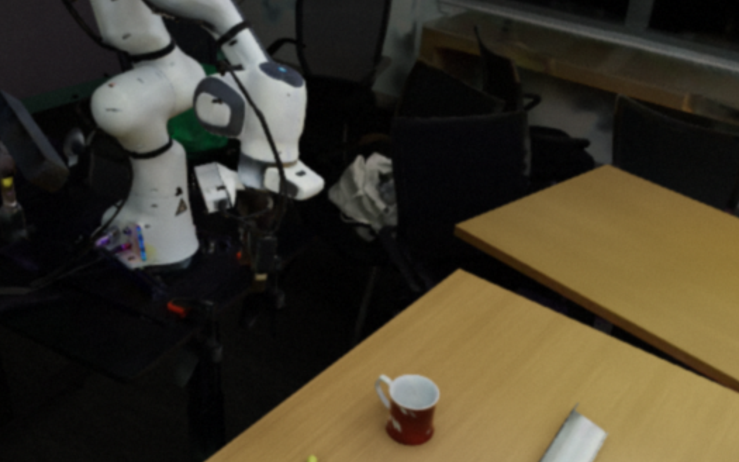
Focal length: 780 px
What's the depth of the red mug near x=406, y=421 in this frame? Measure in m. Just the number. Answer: 1.43
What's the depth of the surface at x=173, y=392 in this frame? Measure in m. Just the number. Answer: 2.60
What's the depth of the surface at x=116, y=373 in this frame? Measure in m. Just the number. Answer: 1.35
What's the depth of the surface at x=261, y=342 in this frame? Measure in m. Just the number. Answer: 2.85
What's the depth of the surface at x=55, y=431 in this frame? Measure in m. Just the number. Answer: 2.43
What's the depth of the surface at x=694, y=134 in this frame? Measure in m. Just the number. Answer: 2.37
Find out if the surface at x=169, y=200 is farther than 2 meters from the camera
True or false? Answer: false
